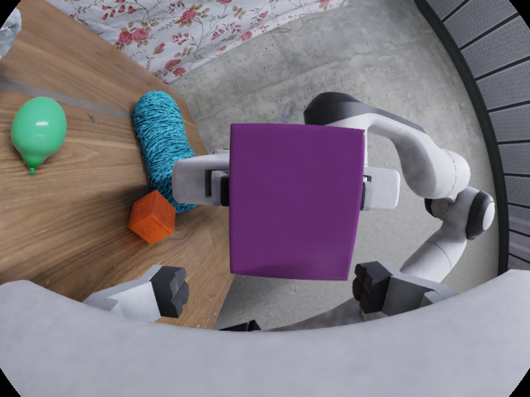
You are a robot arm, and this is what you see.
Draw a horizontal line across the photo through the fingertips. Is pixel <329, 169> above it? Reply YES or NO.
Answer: YES
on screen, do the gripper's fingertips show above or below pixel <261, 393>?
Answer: above
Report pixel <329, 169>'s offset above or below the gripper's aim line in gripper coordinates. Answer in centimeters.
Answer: up by 4.8 cm
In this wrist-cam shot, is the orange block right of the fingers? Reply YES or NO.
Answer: NO
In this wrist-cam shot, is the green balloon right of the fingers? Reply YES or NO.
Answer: NO
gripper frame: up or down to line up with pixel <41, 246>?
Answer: down
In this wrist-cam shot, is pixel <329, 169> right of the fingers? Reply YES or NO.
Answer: YES
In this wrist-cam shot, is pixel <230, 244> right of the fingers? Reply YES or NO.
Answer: NO
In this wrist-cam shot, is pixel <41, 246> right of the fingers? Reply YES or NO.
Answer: NO
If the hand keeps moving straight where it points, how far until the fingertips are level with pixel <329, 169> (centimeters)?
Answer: 2.3 cm
